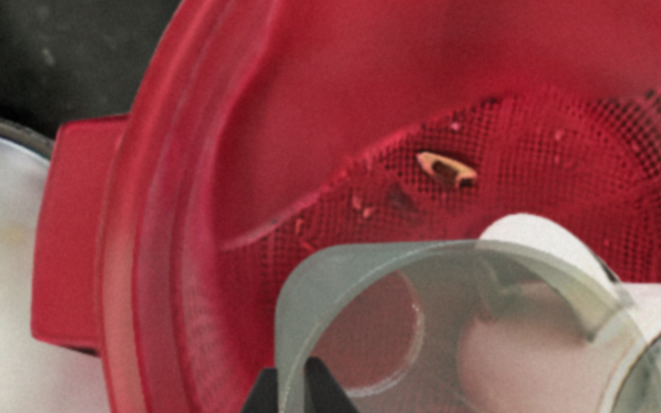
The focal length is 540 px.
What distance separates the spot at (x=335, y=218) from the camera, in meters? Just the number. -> 0.218
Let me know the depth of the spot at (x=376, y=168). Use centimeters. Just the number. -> 22.1
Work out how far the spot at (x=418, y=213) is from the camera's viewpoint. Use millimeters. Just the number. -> 225
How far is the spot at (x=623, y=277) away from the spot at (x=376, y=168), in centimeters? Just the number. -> 11.3
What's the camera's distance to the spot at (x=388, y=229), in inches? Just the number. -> 8.8
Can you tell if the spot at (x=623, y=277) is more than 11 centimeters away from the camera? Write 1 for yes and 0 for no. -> 1
